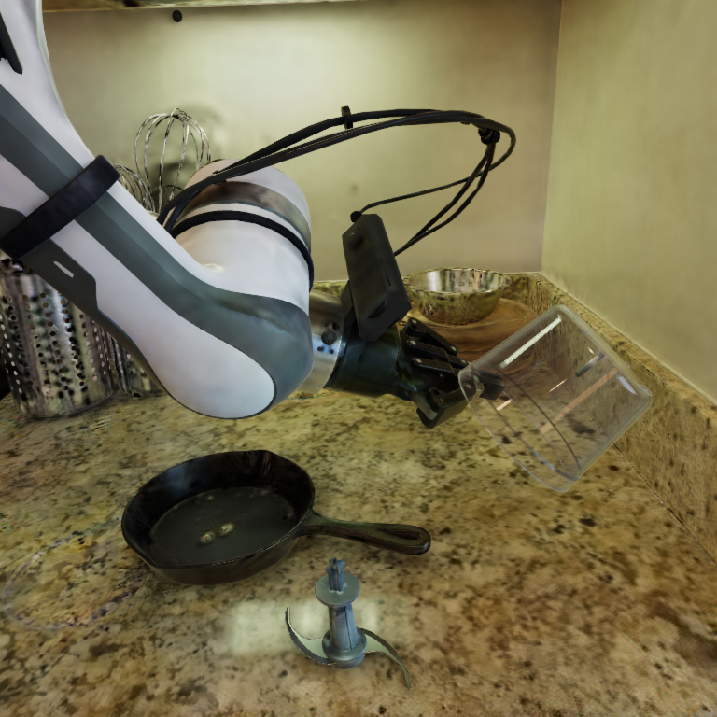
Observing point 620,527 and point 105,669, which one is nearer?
point 105,669

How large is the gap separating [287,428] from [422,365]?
0.220m

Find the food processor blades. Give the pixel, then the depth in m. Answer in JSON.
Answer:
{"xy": [341, 591], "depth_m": 0.352}

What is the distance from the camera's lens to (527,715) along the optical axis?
0.334 metres

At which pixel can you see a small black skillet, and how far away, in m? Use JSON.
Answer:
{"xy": [240, 532], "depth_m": 0.490}

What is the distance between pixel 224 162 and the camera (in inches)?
15.24

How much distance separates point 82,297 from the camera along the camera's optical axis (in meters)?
0.294

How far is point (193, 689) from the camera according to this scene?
1.176 ft

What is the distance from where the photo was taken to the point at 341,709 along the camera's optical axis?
34.3 centimetres

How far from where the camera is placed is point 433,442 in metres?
0.628

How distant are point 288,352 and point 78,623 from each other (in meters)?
0.261

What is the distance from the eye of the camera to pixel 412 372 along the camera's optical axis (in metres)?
0.510

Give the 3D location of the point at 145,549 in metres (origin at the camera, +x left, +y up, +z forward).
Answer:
(0.172, -0.154, 0.469)

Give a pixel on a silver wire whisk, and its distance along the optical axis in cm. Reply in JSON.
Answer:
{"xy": [175, 117], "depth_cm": 75.4}

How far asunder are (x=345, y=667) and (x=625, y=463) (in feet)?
1.162

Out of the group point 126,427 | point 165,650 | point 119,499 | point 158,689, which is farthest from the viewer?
point 126,427

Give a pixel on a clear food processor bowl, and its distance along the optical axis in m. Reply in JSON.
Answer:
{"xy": [558, 416], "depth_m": 0.438}

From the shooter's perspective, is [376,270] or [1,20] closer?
[1,20]

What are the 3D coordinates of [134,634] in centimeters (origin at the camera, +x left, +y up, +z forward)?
(15.4, -18.9, 40.0)

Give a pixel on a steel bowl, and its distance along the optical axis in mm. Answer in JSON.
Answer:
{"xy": [473, 289], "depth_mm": 808}

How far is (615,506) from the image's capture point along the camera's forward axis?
51.2 centimetres

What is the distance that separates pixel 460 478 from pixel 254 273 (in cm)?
32.4
